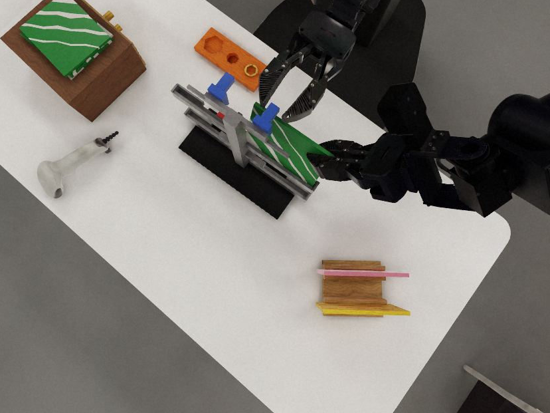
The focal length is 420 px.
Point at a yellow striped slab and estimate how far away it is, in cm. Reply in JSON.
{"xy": [361, 309], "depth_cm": 75.2}
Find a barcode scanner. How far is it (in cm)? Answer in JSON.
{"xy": [53, 178], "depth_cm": 86.3}
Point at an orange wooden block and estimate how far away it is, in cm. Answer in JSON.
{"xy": [232, 52], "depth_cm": 98.0}
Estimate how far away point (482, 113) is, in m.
1.730
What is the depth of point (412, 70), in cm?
147.3
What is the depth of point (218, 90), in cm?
63.6
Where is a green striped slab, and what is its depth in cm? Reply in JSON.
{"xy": [47, 29], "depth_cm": 86.5}
